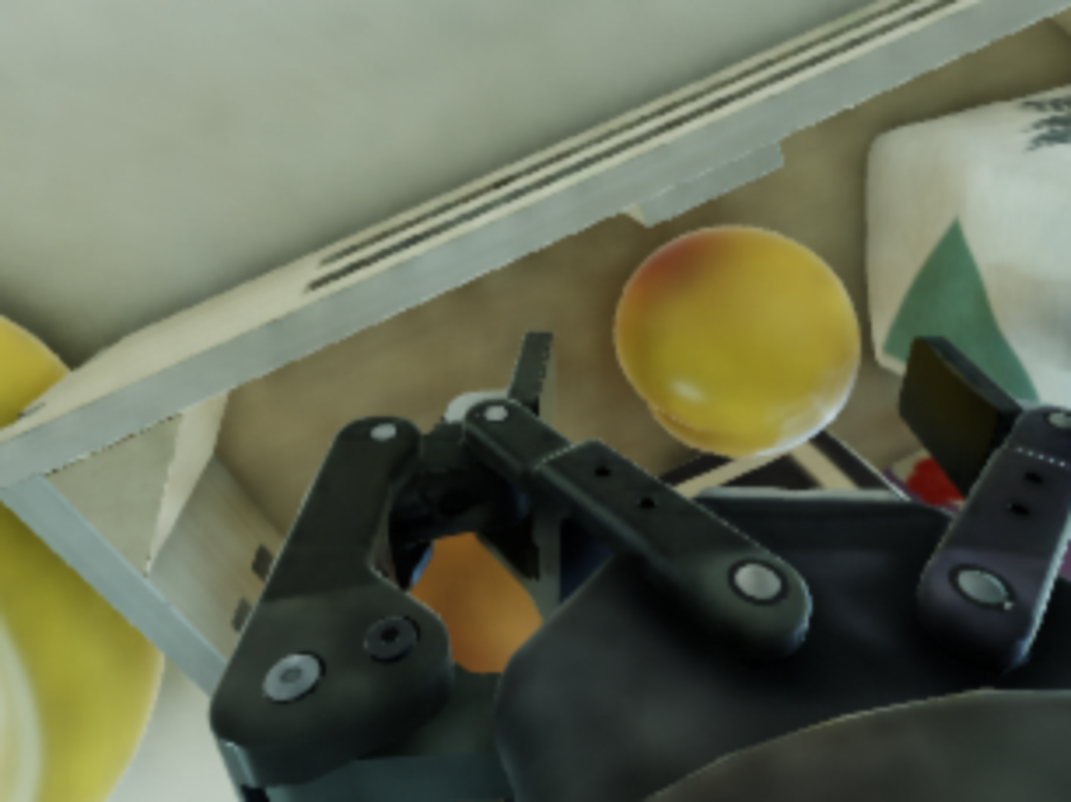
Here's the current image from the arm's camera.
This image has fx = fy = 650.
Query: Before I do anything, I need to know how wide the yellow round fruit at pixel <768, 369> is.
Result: 0.05 m
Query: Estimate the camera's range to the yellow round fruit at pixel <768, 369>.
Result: 0.14 m
